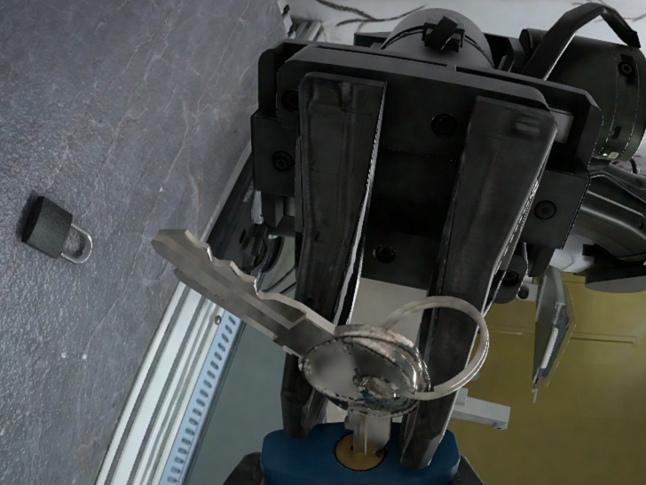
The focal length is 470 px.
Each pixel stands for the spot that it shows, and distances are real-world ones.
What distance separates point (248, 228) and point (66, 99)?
0.237m

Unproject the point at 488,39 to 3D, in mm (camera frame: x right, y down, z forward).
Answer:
(83, -102, 211)

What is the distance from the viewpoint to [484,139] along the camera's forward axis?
95mm

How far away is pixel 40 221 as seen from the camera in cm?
25.4

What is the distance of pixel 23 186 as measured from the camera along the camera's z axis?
0.824 ft

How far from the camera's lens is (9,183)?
0.240 m

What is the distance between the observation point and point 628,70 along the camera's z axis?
162mm

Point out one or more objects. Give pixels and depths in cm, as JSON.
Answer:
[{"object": "black padlock", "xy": [49, 223], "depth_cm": 26.1}]

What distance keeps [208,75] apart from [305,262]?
0.392 m

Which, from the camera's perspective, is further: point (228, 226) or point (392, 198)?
point (228, 226)

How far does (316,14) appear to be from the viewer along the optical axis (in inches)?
24.94

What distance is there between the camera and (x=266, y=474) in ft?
0.262

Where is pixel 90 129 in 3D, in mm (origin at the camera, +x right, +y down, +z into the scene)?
(-166, -78, 297)

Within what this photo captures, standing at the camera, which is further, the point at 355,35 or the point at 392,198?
the point at 355,35

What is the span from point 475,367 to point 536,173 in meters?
0.050

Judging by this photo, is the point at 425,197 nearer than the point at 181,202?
Yes

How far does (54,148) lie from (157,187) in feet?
0.375

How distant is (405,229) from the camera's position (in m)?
0.138
